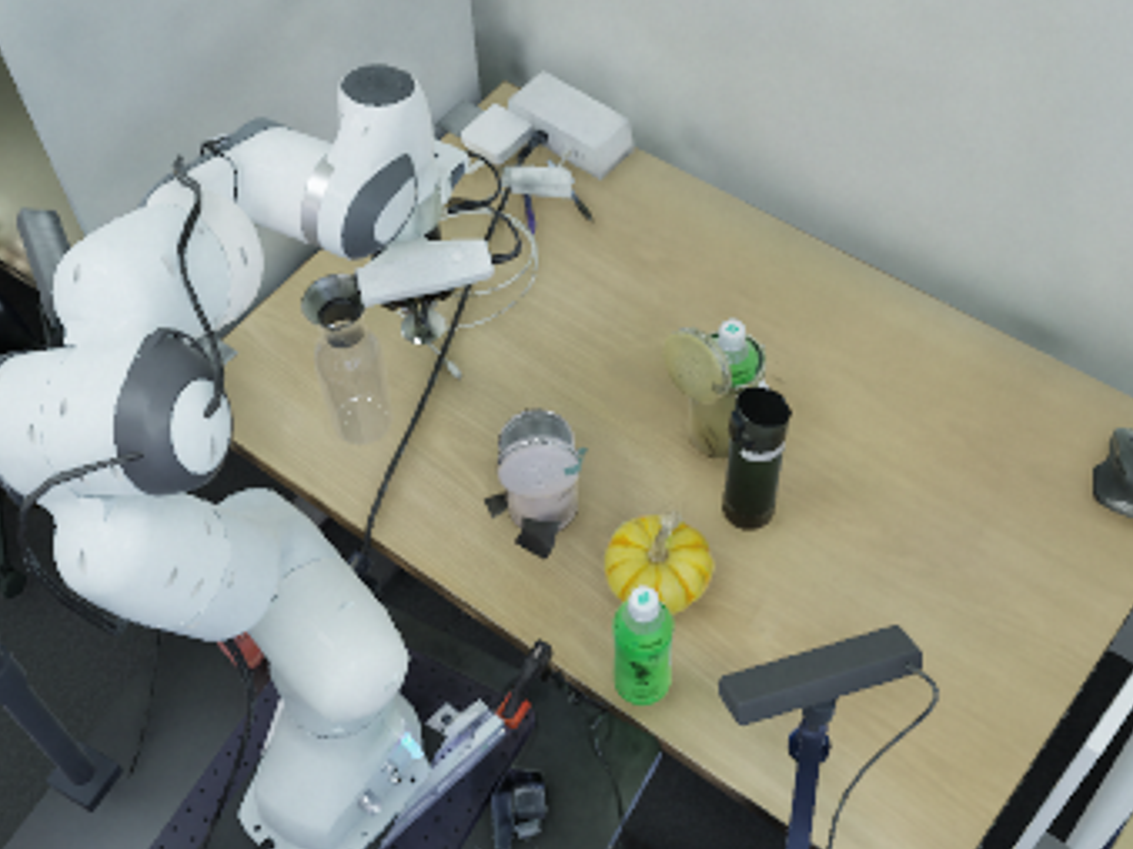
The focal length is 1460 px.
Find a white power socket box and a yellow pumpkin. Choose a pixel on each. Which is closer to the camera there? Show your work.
White power socket box: pixel (596, 155), depth ~ 211.5 cm
Yellow pumpkin: pixel (673, 573), depth ~ 171.4 cm
Comparison: 171.4 < 211.5
Answer: yellow pumpkin
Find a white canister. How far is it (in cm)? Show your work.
Pixel: (553, 479)
Opposite edges: (536, 517), (545, 411)
Apparent size = sqrt((545 - 536)**2 + (517 - 411)**2) = 106 px
True size ~ 13.0 cm
Distance from the camera = focal length * true size / apparent size = 1460 * 13.0 / 106 = 179.1 cm
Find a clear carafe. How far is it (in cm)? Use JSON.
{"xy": [359, 399], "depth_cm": 182.8}
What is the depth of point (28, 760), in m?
2.495
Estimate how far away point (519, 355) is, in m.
1.986
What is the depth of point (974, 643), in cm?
170.9
